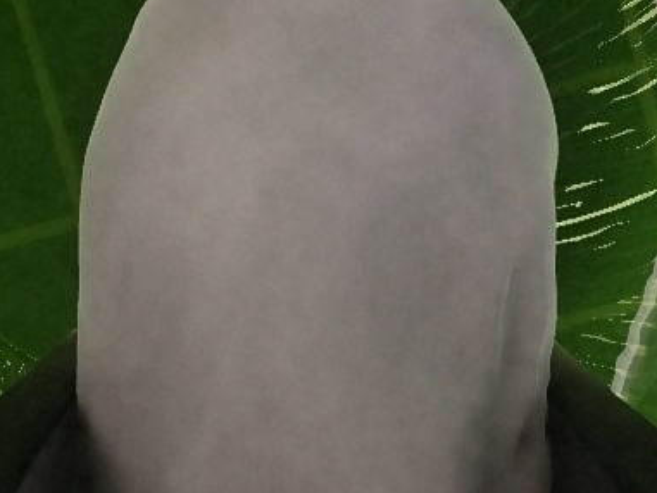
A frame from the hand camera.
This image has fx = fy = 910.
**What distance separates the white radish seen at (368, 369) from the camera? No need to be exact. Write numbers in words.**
Eight centimetres

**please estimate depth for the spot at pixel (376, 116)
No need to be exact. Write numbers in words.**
Nine centimetres

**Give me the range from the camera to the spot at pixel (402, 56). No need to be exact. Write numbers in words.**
Nine centimetres

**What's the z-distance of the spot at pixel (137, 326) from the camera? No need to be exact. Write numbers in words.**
Nine centimetres

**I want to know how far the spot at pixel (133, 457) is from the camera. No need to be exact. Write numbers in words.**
Nine centimetres

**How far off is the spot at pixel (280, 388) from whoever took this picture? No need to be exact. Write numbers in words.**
Eight centimetres

